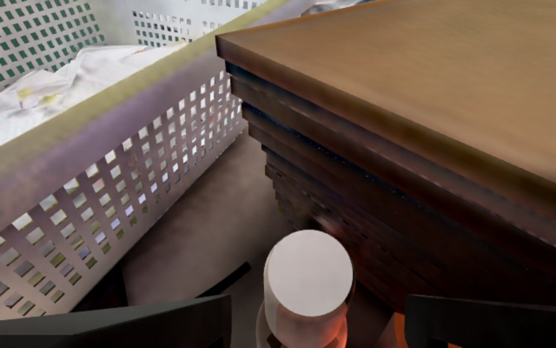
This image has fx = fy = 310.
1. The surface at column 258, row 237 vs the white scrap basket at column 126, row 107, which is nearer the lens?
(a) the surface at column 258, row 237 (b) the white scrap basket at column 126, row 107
b
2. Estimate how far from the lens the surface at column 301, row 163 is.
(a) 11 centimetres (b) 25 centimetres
a
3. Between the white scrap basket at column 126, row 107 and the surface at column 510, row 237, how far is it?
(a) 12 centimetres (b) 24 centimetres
a
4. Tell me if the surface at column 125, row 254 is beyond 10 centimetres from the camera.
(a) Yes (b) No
a
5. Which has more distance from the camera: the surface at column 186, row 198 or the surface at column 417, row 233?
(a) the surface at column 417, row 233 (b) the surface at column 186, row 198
b
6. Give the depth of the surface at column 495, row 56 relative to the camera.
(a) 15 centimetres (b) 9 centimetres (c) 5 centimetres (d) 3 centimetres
b
